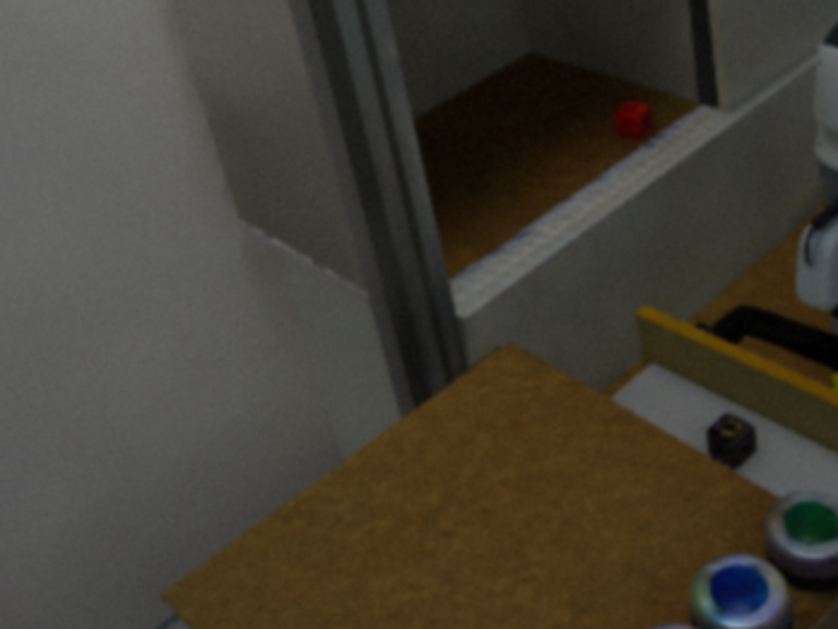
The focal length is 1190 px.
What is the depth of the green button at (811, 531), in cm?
87.2
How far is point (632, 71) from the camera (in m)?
1.56
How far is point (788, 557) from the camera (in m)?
0.88
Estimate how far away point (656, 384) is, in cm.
127.1
